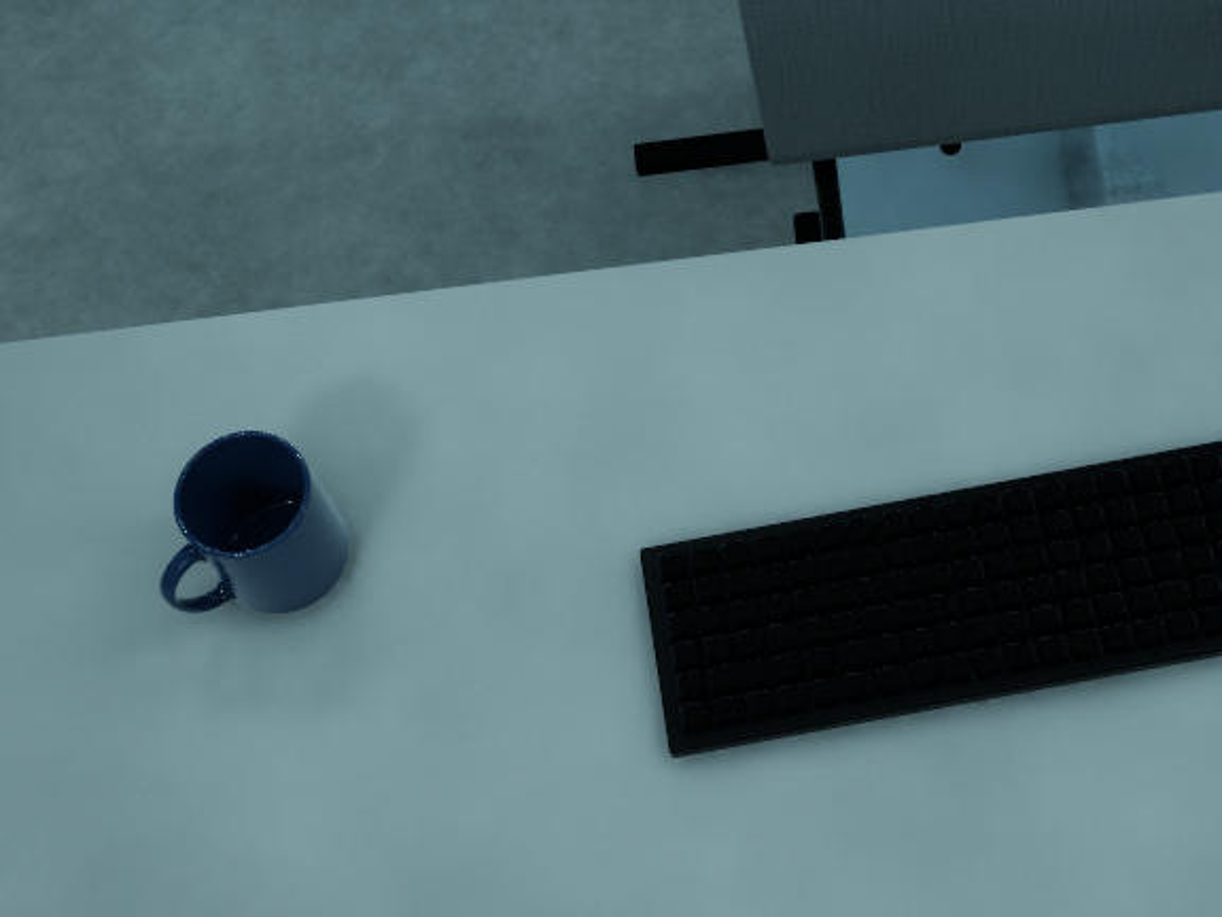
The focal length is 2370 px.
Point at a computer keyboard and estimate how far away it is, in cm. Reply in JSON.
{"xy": [741, 618], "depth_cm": 137.9}
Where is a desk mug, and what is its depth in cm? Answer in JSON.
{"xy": [270, 533], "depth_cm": 144.1}
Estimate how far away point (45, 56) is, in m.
2.506
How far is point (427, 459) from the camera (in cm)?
146.1
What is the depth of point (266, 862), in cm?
136.0
